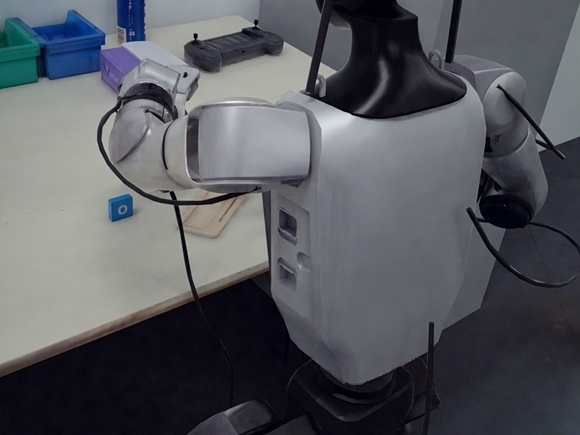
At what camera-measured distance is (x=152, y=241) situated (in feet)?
3.308

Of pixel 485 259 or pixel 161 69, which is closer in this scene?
pixel 161 69

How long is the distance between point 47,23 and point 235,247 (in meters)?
0.766

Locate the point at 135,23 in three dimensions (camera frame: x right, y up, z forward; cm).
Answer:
(-31.2, 39.1, 152.5)

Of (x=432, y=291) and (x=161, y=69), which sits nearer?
(x=432, y=291)

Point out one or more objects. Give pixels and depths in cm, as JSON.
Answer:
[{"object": "dark grey remote controller", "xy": [254, 38], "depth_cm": 156.9}]

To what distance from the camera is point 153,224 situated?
1.040 meters

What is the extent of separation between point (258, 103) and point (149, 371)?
4.441 ft

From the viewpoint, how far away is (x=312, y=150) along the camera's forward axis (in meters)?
0.635

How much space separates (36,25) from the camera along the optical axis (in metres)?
1.493

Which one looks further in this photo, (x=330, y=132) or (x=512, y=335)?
(x=512, y=335)

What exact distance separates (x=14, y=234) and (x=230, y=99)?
498 mm

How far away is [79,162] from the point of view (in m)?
1.157

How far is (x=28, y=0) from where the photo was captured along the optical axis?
145.7 cm

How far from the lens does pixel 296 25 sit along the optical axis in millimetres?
1722

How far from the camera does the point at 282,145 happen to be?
2.051ft

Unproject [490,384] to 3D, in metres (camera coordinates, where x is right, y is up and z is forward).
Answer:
(0.514, -0.426, 1.933)

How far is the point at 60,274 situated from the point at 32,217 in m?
0.135
